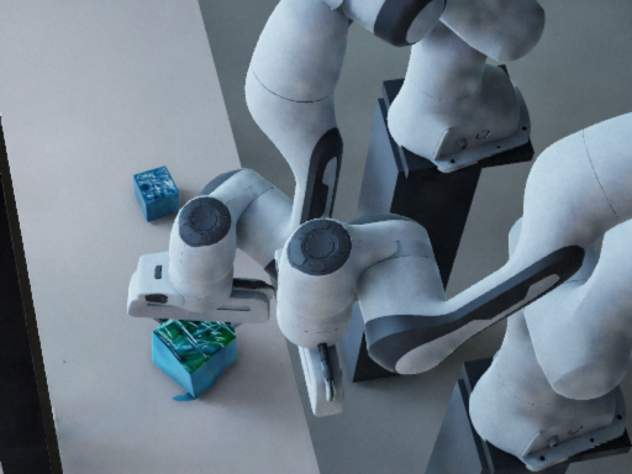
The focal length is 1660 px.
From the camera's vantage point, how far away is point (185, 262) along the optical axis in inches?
85.04

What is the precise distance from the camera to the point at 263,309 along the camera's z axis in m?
2.309

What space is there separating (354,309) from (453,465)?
64.5 centimetres

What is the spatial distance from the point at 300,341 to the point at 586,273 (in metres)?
0.377

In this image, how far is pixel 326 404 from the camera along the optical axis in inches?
76.48

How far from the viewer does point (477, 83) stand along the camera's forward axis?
2449mm

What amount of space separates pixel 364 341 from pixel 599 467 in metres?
0.530

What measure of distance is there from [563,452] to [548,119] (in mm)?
1394

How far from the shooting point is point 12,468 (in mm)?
2412

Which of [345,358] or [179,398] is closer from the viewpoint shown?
[179,398]

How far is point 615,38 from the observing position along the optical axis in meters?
3.714

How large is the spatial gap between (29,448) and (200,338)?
0.290m

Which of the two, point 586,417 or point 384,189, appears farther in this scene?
point 384,189

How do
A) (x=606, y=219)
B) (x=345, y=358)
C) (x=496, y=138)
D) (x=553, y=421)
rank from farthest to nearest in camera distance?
(x=345, y=358)
(x=496, y=138)
(x=553, y=421)
(x=606, y=219)

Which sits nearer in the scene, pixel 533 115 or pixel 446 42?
pixel 446 42

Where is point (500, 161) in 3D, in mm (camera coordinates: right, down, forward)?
(287, -118, 2578)

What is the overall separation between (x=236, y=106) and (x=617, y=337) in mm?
1696

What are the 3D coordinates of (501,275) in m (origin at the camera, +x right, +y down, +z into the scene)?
(0.200, 0.042, 1.781)

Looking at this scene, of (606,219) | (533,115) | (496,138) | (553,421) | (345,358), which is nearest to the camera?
(606,219)

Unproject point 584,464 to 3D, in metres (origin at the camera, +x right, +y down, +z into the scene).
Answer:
(0.517, 0.439, 3.192)

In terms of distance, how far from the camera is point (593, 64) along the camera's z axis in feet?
12.051

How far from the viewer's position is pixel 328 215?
2.170m

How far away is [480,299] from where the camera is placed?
5.852 feet
